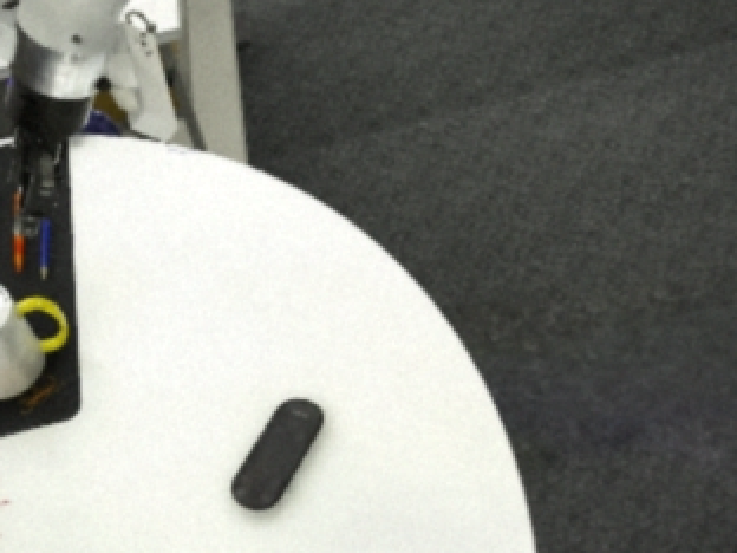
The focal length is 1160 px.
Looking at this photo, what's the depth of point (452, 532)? 1016 mm
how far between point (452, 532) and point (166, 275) 425 mm
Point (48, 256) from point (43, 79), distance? 391 mm
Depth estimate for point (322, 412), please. 1096 mm
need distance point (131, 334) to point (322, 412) 236 mm
